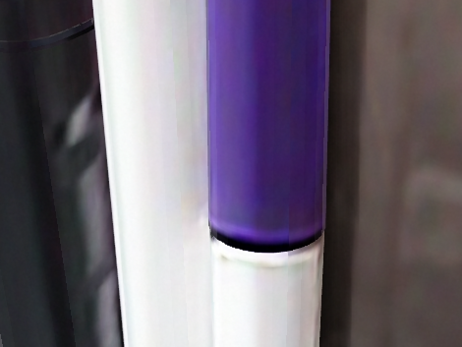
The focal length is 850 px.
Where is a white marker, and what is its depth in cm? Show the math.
Location: (266, 344)
Edge pixels: (212, 332), (319, 332)
Span in pixels = 319 - 212 = 107 px
Physical span ~ 1.2 cm
Depth = focal length * physical span / span in pixels = 850 * 1.2 / 107 = 9.5 cm
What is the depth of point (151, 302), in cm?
9.8
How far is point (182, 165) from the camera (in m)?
0.090
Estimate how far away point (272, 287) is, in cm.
9.0
